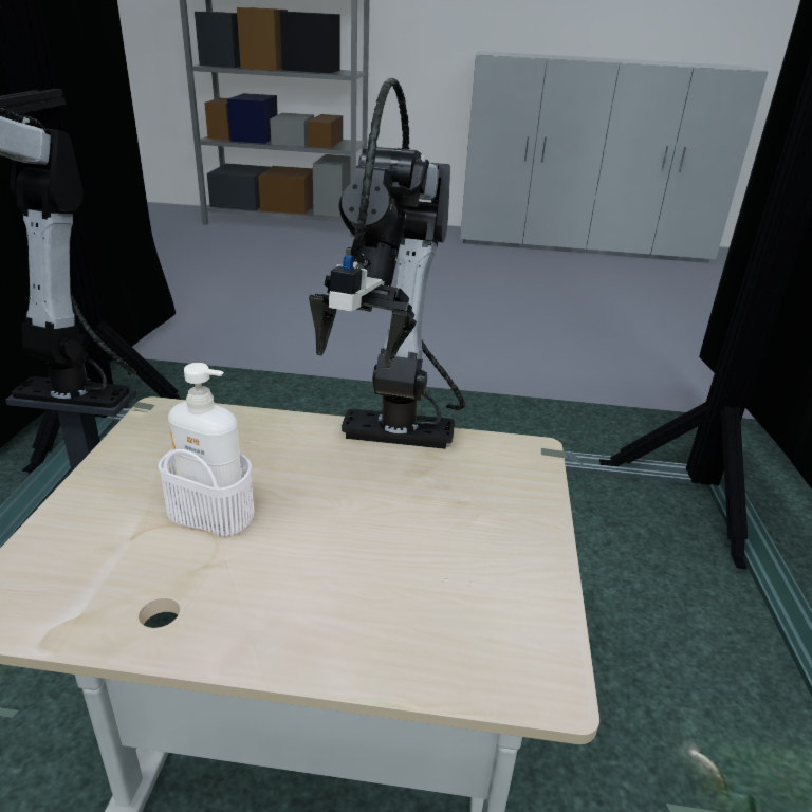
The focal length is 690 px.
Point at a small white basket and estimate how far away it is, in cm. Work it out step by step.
Pixel: (178, 516)
Edge pixels: (164, 492), (252, 492)
Size in pixels = 252 − 164 = 88 px
True size ≈ 12.6 cm
Distance from the camera = focal length × true size / size in pixels = 690 × 12.6 / 88 = 98.8 cm
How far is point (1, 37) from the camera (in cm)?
182.6
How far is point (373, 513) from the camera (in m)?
1.053
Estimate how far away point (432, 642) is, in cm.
84.4
